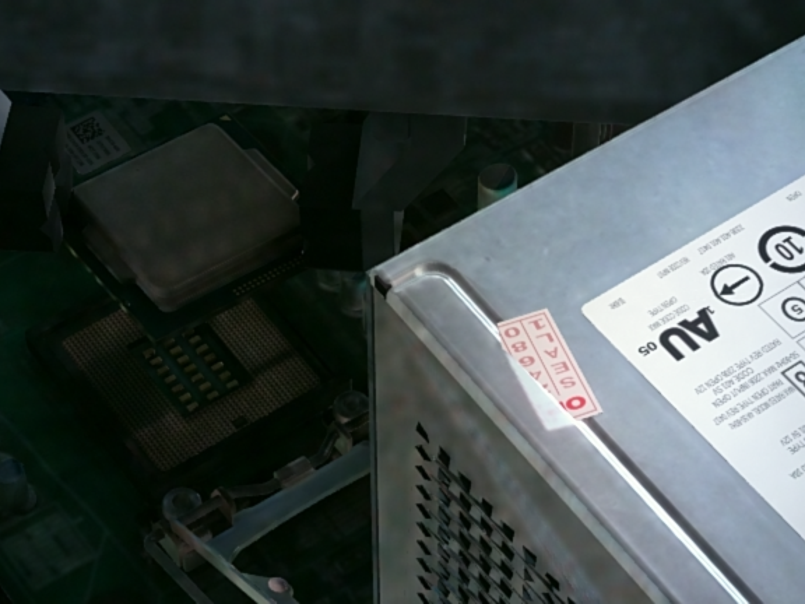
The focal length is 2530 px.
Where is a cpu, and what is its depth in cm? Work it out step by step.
Position in the image: (189, 211)
Edge pixels: (93, 276), (292, 174)
Size in pixels = √((292 − 93)² + (276 − 174)²) = 224 px
Actual size ≈ 3.8 cm
Depth = focal length × actual size ÷ size in pixels = 2530 × 3.8 ÷ 224 = 42.9 cm
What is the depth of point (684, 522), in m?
0.27
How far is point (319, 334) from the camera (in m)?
0.46
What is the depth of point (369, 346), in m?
0.30
